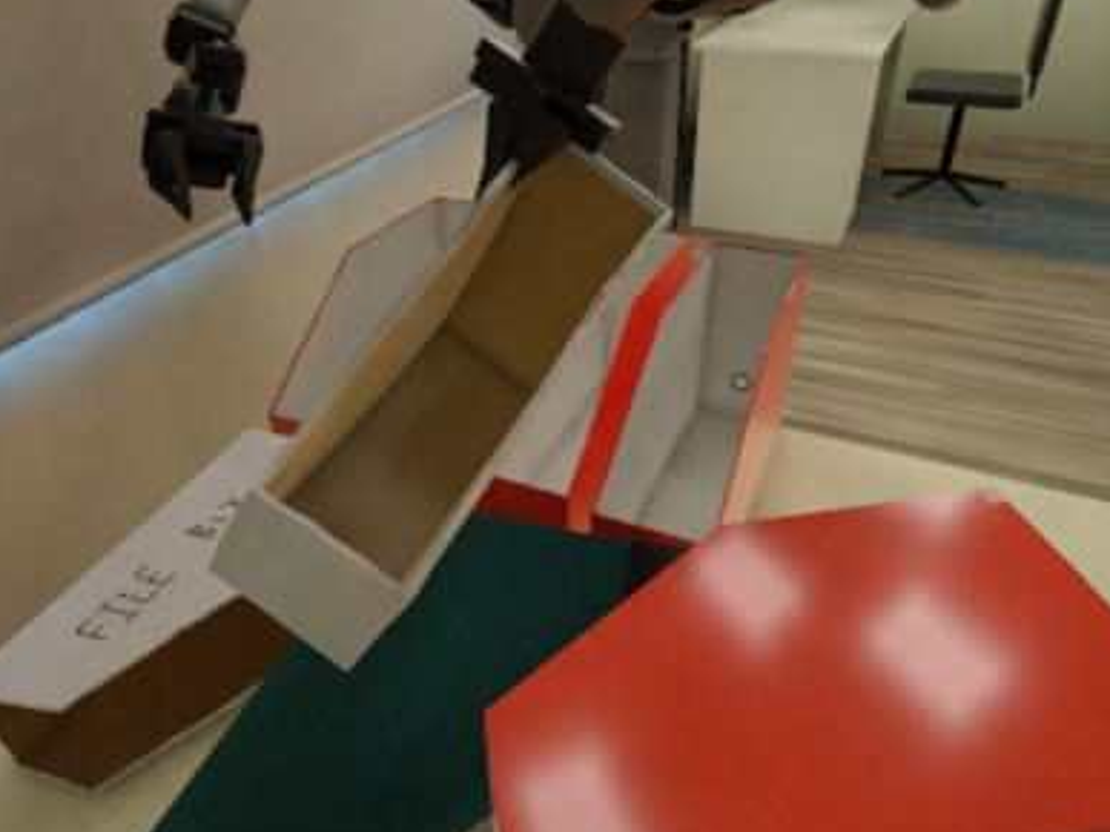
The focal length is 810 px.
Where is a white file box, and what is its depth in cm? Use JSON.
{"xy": [463, 388], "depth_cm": 71.7}
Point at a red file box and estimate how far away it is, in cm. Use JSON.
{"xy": [850, 770], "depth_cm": 41.9}
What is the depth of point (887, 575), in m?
0.532
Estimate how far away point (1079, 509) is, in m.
0.934
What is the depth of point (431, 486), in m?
0.634
